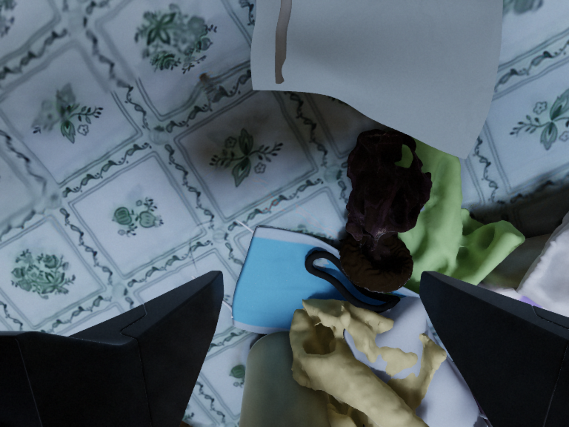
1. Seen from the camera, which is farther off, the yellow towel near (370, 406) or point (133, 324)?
The yellow towel near (370, 406)
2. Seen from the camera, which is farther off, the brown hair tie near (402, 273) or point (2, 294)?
Point (2, 294)
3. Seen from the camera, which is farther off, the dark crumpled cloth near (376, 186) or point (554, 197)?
Point (554, 197)
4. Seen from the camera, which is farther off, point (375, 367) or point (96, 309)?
Point (96, 309)
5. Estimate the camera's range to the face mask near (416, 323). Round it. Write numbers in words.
Twenty centimetres
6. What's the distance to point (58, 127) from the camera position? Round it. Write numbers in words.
Twenty-one centimetres
